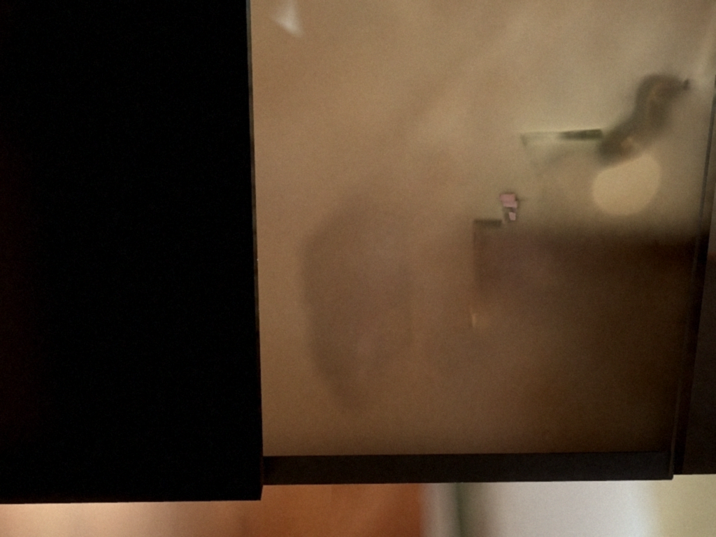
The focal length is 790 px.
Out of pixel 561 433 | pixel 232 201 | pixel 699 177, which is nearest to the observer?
pixel 232 201

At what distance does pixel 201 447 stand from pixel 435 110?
1.012 metres

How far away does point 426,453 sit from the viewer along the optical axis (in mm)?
2124

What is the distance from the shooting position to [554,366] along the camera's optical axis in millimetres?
2075

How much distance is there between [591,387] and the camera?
82.42 inches

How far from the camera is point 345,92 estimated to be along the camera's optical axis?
1.884 metres

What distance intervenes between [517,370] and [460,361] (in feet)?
0.498

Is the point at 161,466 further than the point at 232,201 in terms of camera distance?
Yes

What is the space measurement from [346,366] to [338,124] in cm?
61.8

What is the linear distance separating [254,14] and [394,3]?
32.6cm

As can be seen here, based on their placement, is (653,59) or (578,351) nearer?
(653,59)

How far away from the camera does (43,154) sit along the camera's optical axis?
1796mm

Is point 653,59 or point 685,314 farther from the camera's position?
point 685,314

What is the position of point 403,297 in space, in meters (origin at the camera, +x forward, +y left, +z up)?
(2.014, -0.115, -0.074)

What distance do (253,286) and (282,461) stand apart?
1.714 feet

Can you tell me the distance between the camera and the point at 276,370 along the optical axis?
205.0cm

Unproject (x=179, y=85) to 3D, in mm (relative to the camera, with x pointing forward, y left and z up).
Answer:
(1770, 398, 408)

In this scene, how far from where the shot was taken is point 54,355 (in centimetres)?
191.5

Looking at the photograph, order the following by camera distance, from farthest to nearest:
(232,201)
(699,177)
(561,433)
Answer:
1. (561,433)
2. (699,177)
3. (232,201)

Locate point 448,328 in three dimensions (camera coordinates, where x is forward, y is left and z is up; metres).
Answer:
(2.039, -0.233, -0.154)

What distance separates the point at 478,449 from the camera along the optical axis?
2.126 m

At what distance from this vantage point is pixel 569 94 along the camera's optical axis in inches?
74.93

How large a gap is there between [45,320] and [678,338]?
62.65 inches
